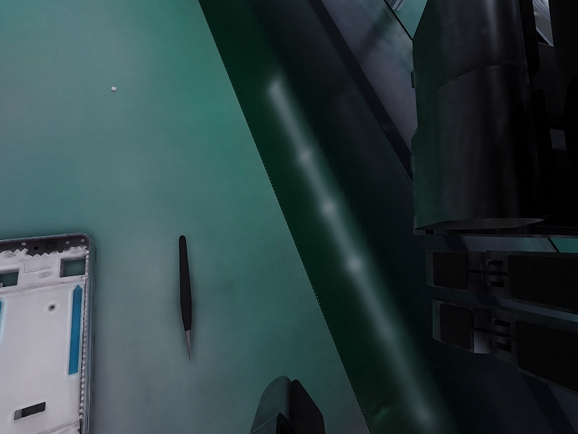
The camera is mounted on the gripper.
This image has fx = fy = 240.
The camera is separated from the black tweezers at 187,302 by 251 millimetres.
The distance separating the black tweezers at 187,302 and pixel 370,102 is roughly 519 millimetres.
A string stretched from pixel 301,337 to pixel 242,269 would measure 102 millimetres.
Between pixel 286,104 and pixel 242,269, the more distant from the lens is pixel 286,104.
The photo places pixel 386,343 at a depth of 317 millimetres.
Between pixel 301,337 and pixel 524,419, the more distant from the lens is pixel 524,419.
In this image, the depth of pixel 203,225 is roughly 293 millimetres.
